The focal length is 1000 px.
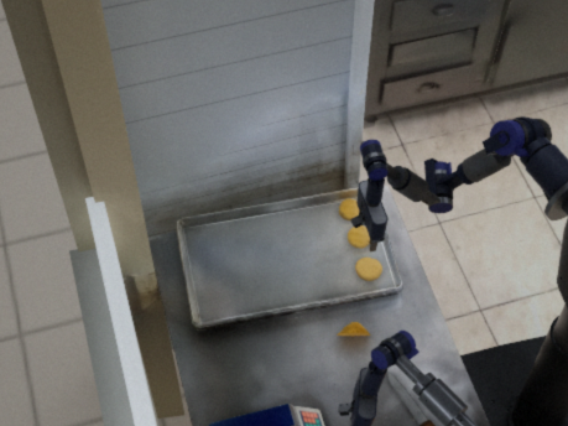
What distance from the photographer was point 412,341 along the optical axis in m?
2.42

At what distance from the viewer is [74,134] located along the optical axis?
2.39 m

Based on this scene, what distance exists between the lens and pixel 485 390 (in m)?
3.31

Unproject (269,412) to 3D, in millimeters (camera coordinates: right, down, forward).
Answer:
(-40, 532, 2660)

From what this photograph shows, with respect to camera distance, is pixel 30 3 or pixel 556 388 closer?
pixel 30 3

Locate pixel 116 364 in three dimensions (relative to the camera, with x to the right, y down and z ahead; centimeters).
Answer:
(-42.6, 38.7, 256.9)

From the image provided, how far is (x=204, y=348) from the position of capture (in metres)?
2.90

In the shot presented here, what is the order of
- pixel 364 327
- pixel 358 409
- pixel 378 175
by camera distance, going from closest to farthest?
pixel 358 409 → pixel 378 175 → pixel 364 327

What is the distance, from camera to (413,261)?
3072mm

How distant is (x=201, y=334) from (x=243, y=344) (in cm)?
12.8

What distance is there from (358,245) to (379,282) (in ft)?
0.46

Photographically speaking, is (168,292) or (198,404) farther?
(168,292)

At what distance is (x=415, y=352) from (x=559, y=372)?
0.62 m

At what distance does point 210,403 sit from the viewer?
2.80 meters

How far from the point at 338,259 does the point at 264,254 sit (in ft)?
0.74

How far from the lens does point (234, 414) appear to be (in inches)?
109.50

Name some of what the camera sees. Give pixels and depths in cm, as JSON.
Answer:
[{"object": "baking tray", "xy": [229, 266], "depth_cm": 302.4}]

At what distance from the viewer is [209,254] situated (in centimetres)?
305.0
